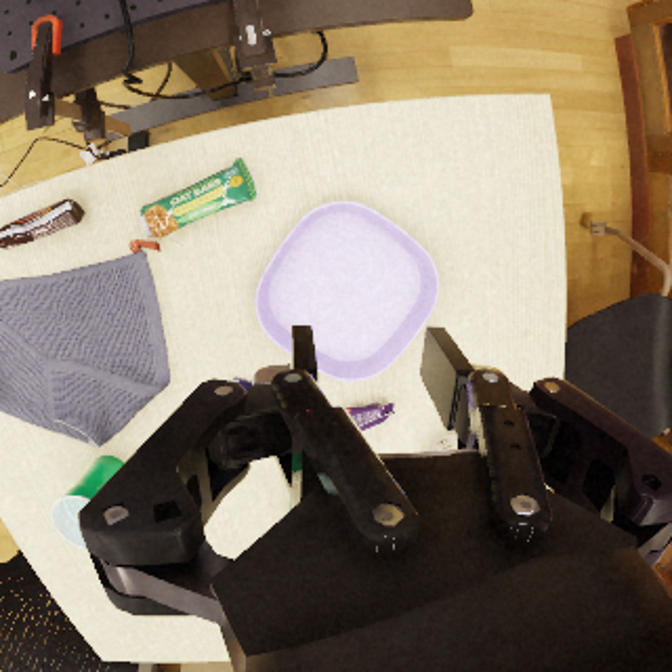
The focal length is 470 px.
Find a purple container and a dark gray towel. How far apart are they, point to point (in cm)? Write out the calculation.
Purple container: pixel (372, 267), depth ~ 50.9 cm
Dark gray towel: pixel (80, 320), depth ~ 52.6 cm
Offset in the image plane ~ 35.1 cm
Depth offset = 52.6 - 50.9 = 1.7 cm
Total distance = sqrt(offset in the image plane**2 + depth offset**2) = sqrt(35.1**2 + 1.7**2) = 35.1 cm
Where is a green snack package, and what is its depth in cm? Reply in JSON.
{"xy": [177, 211], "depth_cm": 46.1}
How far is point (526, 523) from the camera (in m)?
0.068
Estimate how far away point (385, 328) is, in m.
0.536
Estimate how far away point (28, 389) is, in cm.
56.0
